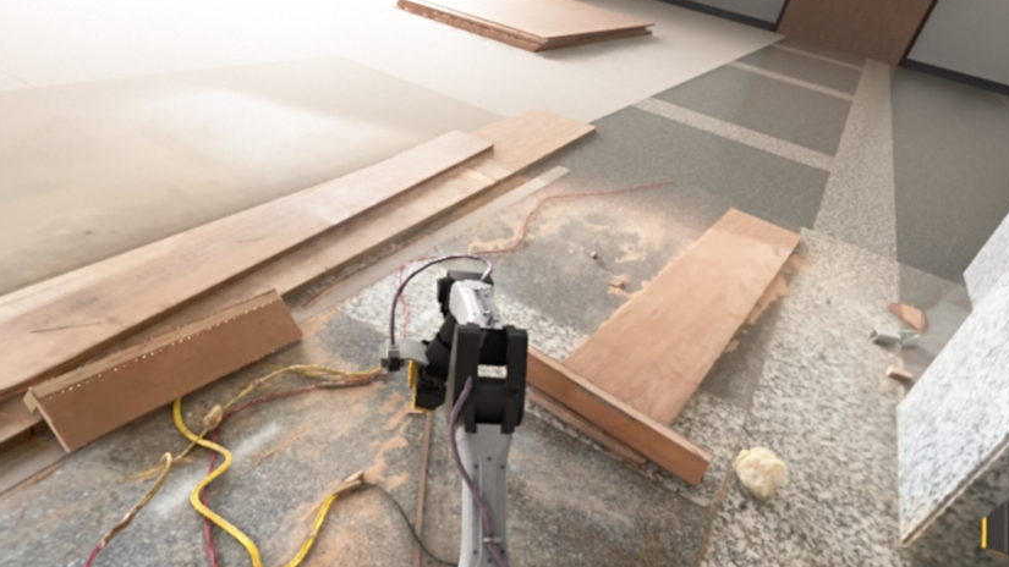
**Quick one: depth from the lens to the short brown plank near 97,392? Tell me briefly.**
0.90 m.

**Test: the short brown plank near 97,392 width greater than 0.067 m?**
Yes.

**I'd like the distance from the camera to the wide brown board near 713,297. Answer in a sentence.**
I'd estimate 1.62 m.

